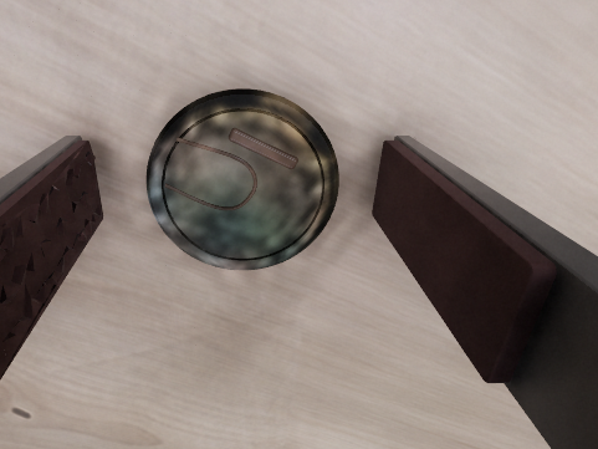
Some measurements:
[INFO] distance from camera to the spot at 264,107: 94 mm
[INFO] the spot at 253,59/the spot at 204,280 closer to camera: the spot at 253,59
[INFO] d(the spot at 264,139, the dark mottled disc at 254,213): 19 mm
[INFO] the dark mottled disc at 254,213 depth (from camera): 105 mm
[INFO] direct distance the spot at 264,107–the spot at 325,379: 94 mm
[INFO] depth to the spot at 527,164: 113 mm
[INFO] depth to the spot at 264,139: 97 mm
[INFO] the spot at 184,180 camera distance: 99 mm
